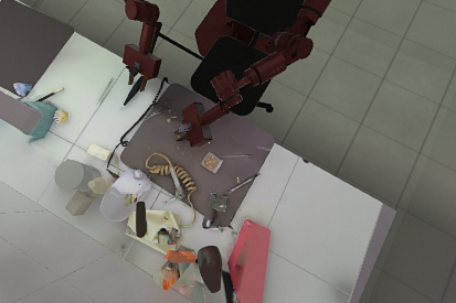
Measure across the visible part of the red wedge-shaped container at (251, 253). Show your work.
True size: about 11.4 cm
Edge pixels: (229, 274), (264, 279)
Size in pixels = sqrt((264 - 229)^2 + (279 - 274)^2) = 35 px
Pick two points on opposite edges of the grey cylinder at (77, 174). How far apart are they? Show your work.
True size: about 9.2 cm
Edge pixels: (76, 190), (79, 162)
Size in pixels = sqrt((79 - 76)^2 + (190 - 162)^2) = 28 px
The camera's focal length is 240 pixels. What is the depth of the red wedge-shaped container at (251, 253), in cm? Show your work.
Depth = focal length * true size / size in pixels = 240 * 11.4 / 35 = 78.2 cm
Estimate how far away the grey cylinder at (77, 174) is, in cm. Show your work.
Depth = focal length * true size / size in pixels = 240 * 9.2 / 28 = 78.9 cm
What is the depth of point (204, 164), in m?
0.89
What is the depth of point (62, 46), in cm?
108.0
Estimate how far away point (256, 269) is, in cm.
78.9
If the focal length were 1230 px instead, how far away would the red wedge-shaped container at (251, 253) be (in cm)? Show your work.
Depth = focal length * true size / size in pixels = 1230 * 11.4 / 35 = 400.6 cm
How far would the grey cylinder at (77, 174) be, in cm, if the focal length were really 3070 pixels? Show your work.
Depth = focal length * true size / size in pixels = 3070 * 9.2 / 28 = 1008.7 cm
